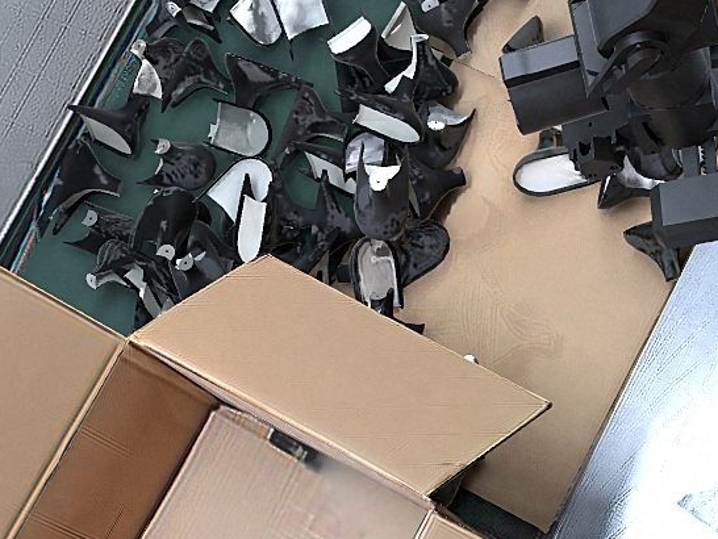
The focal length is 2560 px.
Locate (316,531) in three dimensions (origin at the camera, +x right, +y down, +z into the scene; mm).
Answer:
(-33, 202, 1974)

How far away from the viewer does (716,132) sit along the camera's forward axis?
177.6 cm

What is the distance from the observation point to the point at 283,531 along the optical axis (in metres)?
1.99

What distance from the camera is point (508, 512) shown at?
1.98 metres

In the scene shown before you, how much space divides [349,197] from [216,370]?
12.18 inches

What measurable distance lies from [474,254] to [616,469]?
23.4 cm

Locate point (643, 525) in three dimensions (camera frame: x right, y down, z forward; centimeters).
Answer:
(21.3, 19.2, 191.7)

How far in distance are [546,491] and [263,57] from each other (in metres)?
0.50

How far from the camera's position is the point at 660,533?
1.91 metres

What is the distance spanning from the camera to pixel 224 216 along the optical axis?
2160 mm

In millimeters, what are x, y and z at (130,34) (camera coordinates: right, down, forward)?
(-204, -210, 2291)

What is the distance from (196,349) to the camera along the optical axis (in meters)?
1.90

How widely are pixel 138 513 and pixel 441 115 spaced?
0.41 m

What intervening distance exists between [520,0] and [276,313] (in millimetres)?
383

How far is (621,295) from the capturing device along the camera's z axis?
6.589 ft

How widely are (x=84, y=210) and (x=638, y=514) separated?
603 millimetres

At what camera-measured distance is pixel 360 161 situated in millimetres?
2065

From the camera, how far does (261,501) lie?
2.00 metres
